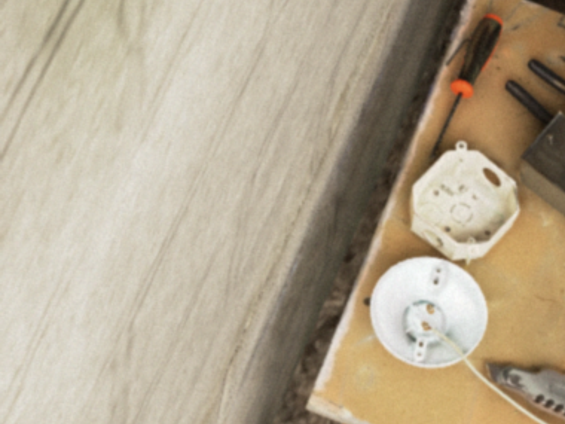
Am I right that the white octagonal junction box located at (446, 203) is wider than 0.2m?
(A) No
(B) Yes
A

